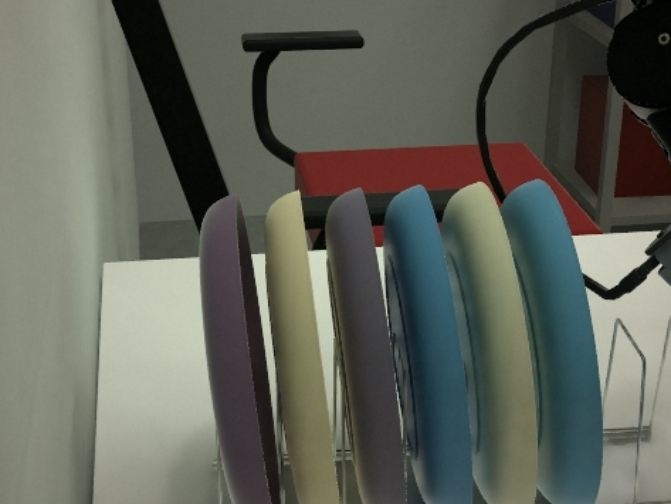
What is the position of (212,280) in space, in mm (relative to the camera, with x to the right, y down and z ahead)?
(-63, 14, 602)

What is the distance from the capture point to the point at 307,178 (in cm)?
215.6

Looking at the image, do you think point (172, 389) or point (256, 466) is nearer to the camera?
point (256, 466)

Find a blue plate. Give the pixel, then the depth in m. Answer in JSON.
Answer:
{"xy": [407, 308], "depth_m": 0.618}

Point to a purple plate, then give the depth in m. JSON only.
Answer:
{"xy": [366, 393], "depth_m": 0.595}

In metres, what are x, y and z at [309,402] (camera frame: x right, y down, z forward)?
(-0.013, 0.075, 0.588)

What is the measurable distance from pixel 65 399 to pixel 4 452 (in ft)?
0.78

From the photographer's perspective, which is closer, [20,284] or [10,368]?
[10,368]

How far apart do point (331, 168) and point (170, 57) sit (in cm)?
78.1

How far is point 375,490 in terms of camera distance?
621mm

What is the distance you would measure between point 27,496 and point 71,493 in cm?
18.4

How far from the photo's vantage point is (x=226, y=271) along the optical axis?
600mm

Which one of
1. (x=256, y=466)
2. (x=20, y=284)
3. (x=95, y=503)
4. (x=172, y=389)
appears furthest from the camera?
(x=172, y=389)

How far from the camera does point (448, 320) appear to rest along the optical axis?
1.961 ft

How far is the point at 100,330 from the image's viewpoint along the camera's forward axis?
973mm

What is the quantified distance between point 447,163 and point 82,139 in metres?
1.37

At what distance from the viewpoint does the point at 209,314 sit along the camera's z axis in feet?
1.96

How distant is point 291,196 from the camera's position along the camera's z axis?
25.92 inches

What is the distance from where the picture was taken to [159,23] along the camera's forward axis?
1.43 metres
